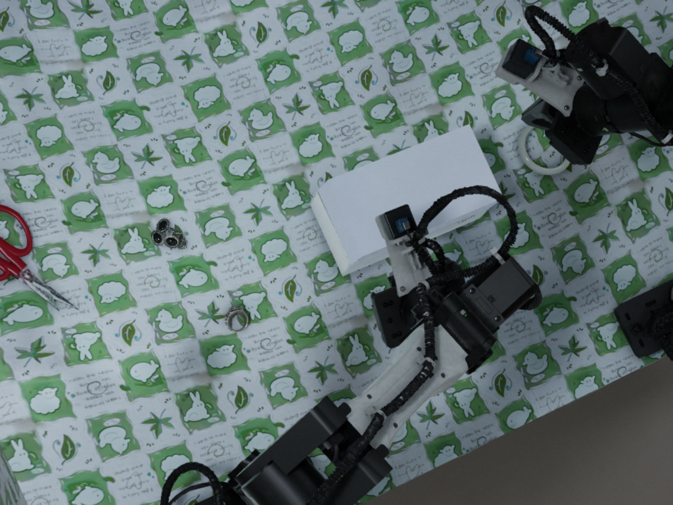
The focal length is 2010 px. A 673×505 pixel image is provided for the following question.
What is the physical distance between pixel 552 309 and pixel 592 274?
70mm

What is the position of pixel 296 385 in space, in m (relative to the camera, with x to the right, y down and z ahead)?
(-0.046, 0.152, 2.295)

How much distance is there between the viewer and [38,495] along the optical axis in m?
2.192

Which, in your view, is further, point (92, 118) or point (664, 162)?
point (664, 162)

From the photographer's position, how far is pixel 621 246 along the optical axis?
2.438 m

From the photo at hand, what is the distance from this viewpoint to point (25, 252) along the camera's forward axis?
2250 mm

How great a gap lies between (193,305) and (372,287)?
8.40 inches

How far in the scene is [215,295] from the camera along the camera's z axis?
2.299m

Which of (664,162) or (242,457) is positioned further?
(664,162)

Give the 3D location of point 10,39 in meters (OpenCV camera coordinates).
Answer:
(-0.376, -0.246, 2.319)

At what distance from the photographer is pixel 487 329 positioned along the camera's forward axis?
200.1 centimetres

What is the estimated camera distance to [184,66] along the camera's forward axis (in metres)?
2.362

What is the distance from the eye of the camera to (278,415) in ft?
7.485

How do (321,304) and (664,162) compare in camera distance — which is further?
(664,162)

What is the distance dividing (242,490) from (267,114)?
500 millimetres

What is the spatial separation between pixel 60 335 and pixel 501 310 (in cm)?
51.9

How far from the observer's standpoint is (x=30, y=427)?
2.209 metres

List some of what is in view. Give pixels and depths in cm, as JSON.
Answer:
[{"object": "pale jade bangle", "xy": [522, 141], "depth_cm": 242.9}, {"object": "black stone jewelry", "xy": [173, 242], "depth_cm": 229.6}, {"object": "red handled scissors", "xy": [23, 275], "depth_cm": 224.6}]
